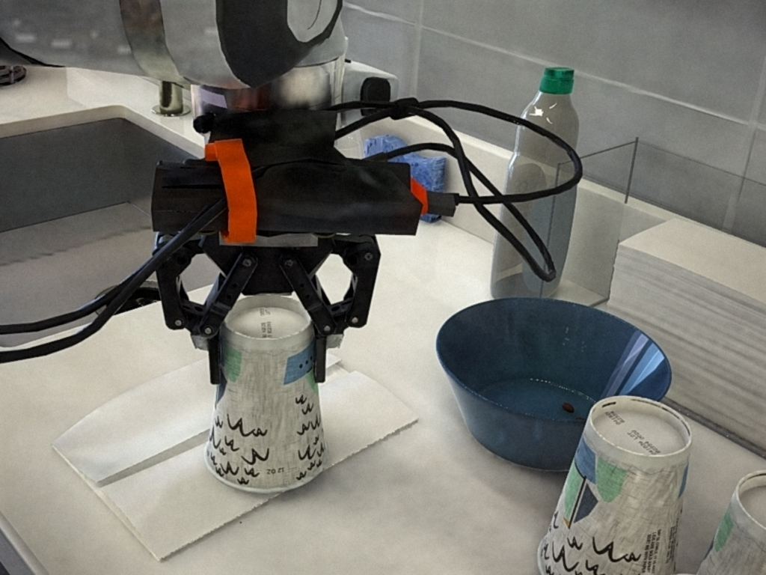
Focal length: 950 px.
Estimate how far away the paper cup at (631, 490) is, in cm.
54.3
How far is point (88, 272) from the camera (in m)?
1.27
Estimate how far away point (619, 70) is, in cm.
87.9
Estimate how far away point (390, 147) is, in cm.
108.7
